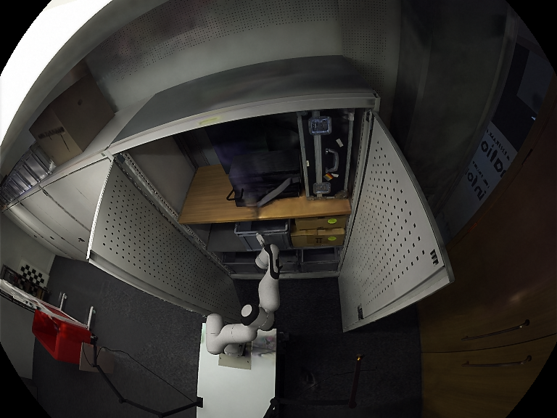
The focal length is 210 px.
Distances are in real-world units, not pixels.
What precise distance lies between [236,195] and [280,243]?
1.779 feet

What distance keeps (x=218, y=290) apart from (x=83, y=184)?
1.404 metres

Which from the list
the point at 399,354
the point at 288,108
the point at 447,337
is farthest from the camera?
the point at 399,354

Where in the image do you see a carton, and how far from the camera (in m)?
(56, 134), 0.806 m

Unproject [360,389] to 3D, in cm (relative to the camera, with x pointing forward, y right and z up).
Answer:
(146.2, 80.9, -178.8)

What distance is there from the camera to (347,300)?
1562 mm

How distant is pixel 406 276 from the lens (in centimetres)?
51.8

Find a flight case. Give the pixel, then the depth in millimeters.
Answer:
(319, 151), 1024 millimeters

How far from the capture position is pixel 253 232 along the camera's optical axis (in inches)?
59.90

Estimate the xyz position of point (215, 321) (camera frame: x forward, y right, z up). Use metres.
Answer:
(1.065, -0.359, -0.646)

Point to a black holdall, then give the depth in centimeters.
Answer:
(264, 171), 134.2 centimeters

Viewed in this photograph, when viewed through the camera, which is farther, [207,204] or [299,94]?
[207,204]

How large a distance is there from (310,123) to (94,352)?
2002 mm

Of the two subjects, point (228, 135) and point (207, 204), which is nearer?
point (228, 135)

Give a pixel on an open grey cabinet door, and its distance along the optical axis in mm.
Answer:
[394, 235], 614 mm

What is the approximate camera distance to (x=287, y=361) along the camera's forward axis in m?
1.779

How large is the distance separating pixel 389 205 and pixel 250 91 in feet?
2.348

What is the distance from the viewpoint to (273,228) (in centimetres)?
188.9

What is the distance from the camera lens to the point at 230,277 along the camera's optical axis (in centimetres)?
234.1

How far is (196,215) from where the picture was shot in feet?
4.836

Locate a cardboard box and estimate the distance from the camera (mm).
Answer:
(312,240), 1640 mm

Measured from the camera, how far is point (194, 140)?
159.2 cm
